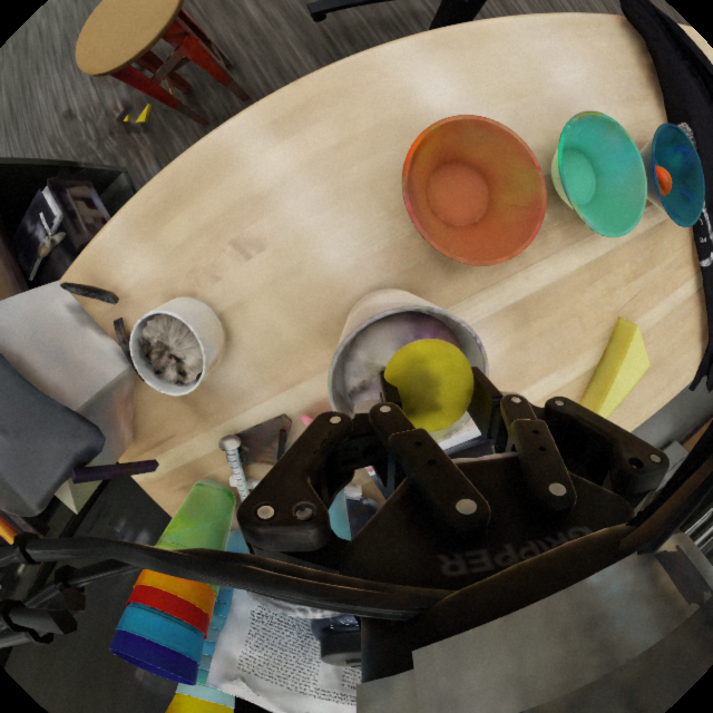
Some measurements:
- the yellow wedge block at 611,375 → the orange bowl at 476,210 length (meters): 0.253
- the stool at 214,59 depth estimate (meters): 0.623
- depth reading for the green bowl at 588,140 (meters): 0.213
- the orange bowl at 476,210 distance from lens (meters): 0.264
